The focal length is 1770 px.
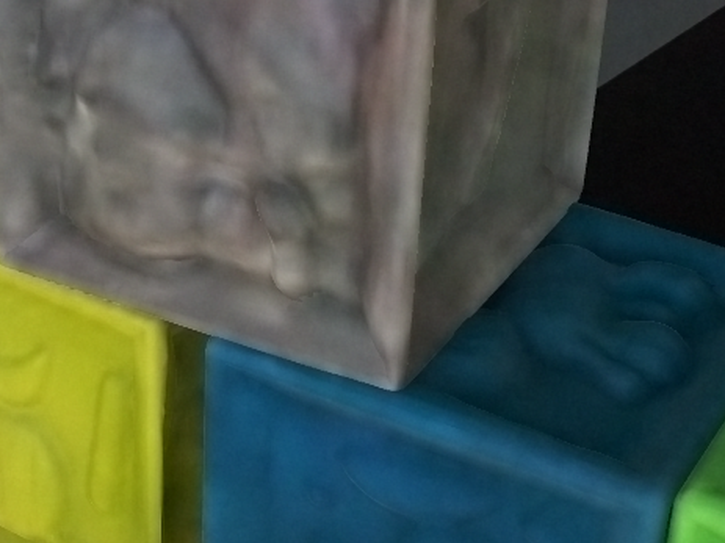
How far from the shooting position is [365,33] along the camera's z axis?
0.176 metres

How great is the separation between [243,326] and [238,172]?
0.058 feet

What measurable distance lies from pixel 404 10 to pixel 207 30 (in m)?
0.024

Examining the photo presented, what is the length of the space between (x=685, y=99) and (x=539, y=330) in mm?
367

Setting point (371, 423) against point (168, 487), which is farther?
point (168, 487)

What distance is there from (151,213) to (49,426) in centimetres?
4.5

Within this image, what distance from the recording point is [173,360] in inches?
8.23

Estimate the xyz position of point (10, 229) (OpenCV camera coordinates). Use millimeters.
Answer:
(-41, -5, 206)

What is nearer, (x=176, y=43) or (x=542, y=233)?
(x=176, y=43)

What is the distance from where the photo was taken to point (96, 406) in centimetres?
22.0

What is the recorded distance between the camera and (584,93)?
22.3cm

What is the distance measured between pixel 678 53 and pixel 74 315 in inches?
16.00

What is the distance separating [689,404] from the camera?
0.193 m

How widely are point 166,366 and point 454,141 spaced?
1.70 inches

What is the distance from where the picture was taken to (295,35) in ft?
0.583

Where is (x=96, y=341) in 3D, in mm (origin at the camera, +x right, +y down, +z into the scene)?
(-32, 9, 215)

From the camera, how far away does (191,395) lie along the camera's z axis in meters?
0.222

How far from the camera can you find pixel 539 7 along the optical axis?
0.207m

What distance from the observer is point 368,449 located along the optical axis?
19.7 cm

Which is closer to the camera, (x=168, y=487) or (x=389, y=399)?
(x=389, y=399)

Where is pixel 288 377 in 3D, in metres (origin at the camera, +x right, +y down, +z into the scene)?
(-0.008, 0.012, 0.193)
